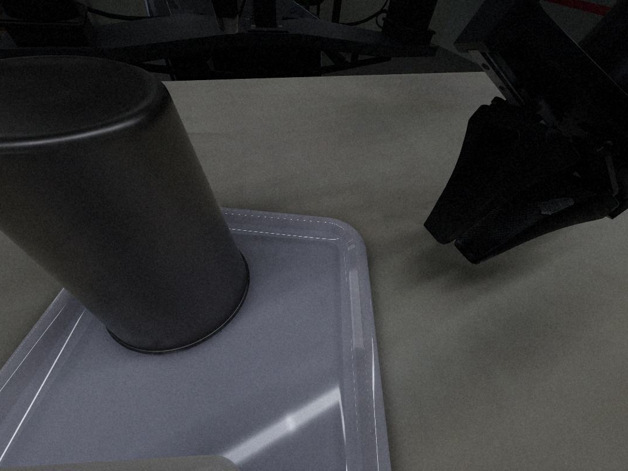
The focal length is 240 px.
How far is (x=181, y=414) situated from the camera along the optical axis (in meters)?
0.130

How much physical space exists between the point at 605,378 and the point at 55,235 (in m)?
0.306

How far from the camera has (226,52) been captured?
451 millimetres

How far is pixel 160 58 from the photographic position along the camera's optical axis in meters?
0.389

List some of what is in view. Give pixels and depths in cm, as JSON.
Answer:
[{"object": "metal cup", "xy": [107, 172], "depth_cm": 7.2}]

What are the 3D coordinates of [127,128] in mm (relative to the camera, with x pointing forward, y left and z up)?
(71, 51, 30)

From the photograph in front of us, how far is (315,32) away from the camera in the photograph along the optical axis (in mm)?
487

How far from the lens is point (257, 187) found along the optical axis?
24.7 cm

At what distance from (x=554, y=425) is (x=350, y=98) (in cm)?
44.8

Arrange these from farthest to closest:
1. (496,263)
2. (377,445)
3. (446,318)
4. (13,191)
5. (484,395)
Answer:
(496,263) → (446,318) → (484,395) → (377,445) → (13,191)

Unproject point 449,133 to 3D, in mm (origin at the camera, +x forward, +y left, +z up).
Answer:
(366, -211, 159)

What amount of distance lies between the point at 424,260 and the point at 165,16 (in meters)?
0.596

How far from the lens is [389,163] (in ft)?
0.972

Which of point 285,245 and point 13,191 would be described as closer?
point 13,191

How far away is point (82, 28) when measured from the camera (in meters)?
0.323

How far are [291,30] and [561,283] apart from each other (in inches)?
22.76

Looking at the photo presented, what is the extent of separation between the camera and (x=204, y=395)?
135 mm
